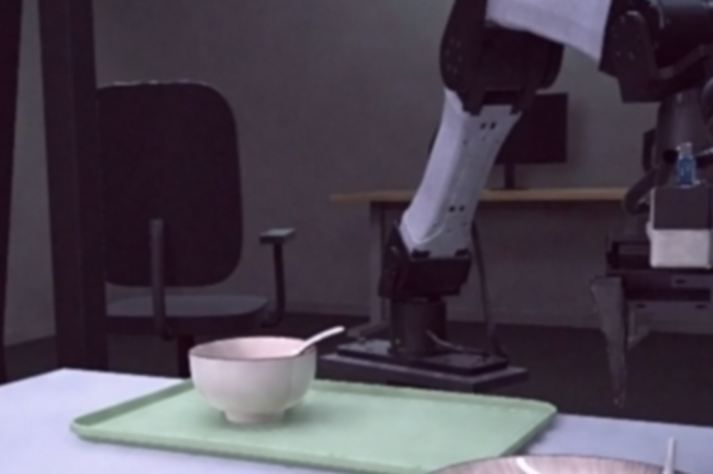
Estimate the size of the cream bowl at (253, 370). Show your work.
Real size ~ 10.8 cm
Opposite edges: (193, 380), (314, 380)
Apparent size = 314 - 193 = 121 px
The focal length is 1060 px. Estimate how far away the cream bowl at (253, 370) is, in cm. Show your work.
Depth = focal length * real size / apparent size = 1060 * 10.8 / 121 = 94.6 cm
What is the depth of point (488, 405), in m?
0.996
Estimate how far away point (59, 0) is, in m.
2.089
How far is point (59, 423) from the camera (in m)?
0.987
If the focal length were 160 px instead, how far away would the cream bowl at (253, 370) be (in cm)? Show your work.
Depth = focal length * real size / apparent size = 160 * 10.8 / 121 = 14.3 cm
